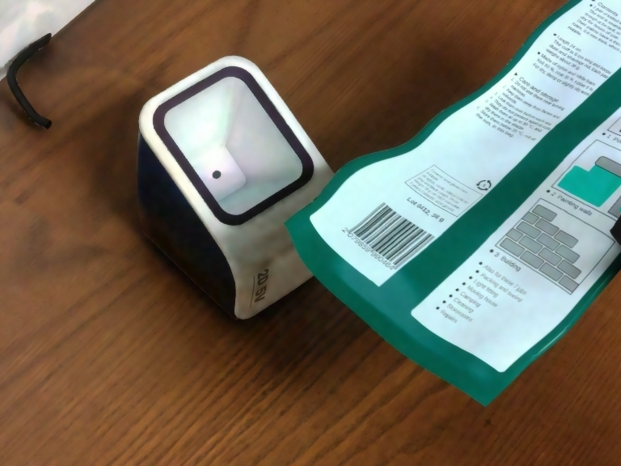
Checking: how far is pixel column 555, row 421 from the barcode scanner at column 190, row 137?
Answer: Approximately 26.8 centimeters.
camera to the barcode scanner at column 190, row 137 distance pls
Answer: Approximately 104.9 centimeters.
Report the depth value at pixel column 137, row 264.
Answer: Approximately 106.7 centimeters.
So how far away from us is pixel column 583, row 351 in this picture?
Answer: Approximately 107.7 centimeters.
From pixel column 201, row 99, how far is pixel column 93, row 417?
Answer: Approximately 19.2 centimeters.
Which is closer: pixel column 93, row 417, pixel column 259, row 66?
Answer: Pixel column 93, row 417.
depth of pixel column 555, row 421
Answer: Approximately 104.5 centimeters.
